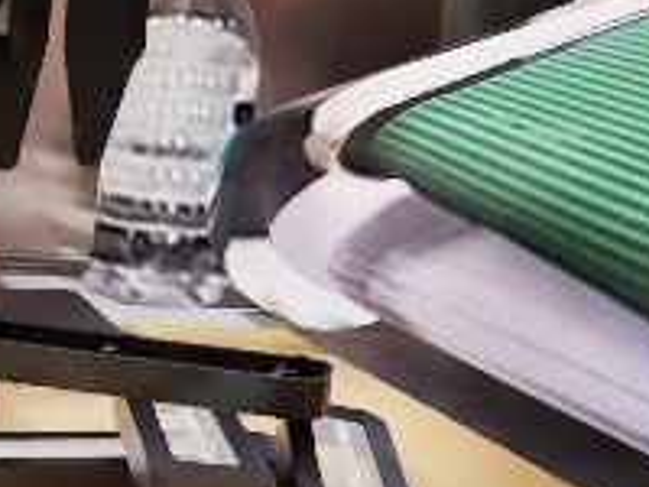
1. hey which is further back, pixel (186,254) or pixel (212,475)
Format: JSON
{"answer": "pixel (186,254)"}
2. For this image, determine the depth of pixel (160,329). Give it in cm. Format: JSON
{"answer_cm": 71.1}
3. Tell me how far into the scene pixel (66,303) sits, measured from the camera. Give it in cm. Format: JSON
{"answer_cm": 70.1}
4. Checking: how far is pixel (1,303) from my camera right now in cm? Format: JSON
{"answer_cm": 68.6}
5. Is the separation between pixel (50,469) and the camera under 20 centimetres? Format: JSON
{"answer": false}
